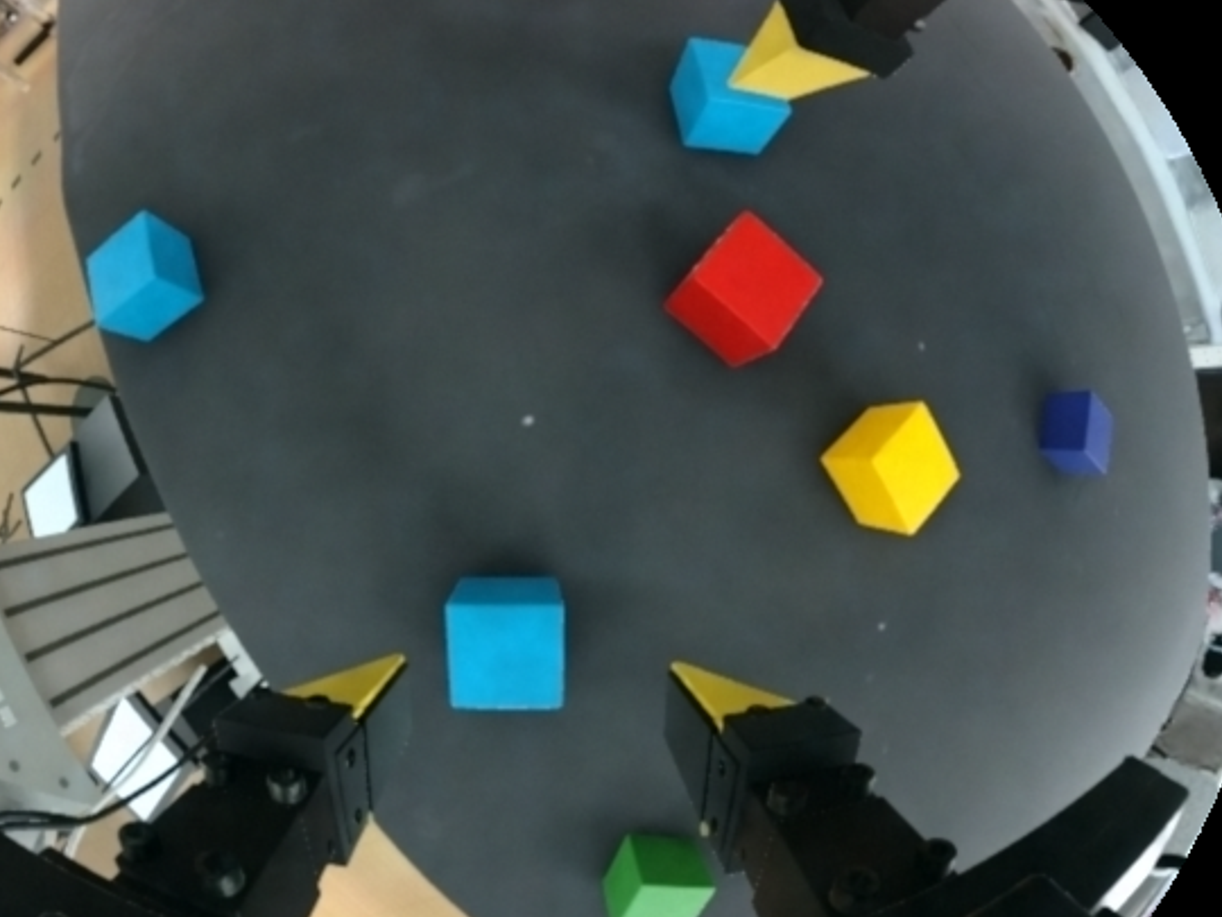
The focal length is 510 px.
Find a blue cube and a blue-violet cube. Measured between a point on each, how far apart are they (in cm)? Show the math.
Blue cube: at (517, 657), depth ≈ 12.8 cm
Blue-violet cube: at (1071, 438), depth ≈ 13.9 cm
Difference in the image plane ≈ 25.5 cm
Depth difference = 13.9 - 12.8 = 1.1 cm
Distance = √(difference in the image plane² + depth difference²) = √(25.5² + 1.1²) = 25.5 cm
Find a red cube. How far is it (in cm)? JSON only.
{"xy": [756, 306], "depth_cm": 12.2}
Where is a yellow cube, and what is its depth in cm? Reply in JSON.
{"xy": [888, 485], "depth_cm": 12.7}
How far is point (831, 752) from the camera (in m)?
0.06
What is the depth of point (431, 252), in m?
0.15
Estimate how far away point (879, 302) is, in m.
0.15
